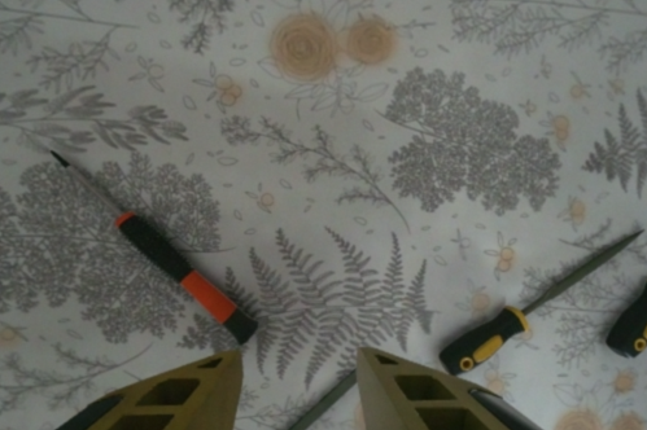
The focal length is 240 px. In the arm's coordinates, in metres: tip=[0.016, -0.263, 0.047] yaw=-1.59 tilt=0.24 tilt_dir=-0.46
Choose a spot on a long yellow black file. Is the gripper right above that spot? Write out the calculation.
Long yellow black file: pixel (645, 319)
Going straight down, the gripper lands at: (291, 297)
Gap right in the image: about 0.234 m
Gap up in the image: about -0.023 m
Image right, in the arm's axes = (cos(yaw), sin(yaw)) = (cos(-1.59), sin(-1.59)) = (-0.019, -1.000)
Image up, in the arm's axes = (-sin(yaw), cos(yaw)) = (1.000, -0.019)
Move = gap right * image right + gap up * image up = 0.234 * (-0.019, -1.000) + (-0.023) * (1.000, -0.019) = (-0.027, -0.234) m
Goal = tip + move = (0.016, -0.263) + (-0.027, -0.234) = (-0.011, -0.497) m
Length of the move = sqrt((-0.027)^2 + (-0.234)^2) = 0.236 m
Lined up (within 0.02 m)? 0.236 >= 0.02, so no
